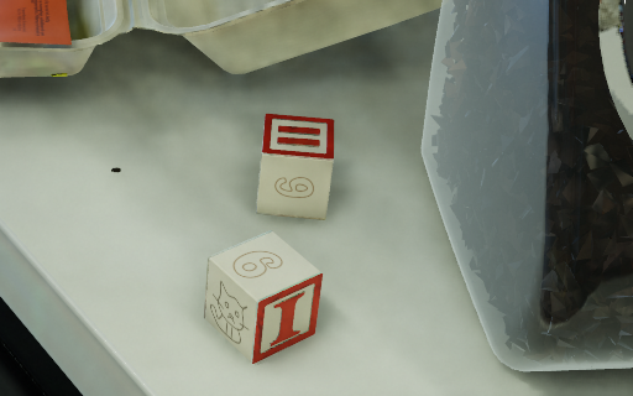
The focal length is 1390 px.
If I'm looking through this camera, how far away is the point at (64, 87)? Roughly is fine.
Roughly 63 cm
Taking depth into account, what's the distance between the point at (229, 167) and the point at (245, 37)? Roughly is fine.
Roughly 6 cm
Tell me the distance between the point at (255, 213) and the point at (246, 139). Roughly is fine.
Roughly 5 cm
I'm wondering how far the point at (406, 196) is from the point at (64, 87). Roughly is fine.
Roughly 17 cm
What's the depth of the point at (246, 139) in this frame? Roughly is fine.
Roughly 61 cm
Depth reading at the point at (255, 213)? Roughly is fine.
Roughly 57 cm
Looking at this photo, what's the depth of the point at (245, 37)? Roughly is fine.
Roughly 60 cm
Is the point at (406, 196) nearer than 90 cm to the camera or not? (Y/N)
Y
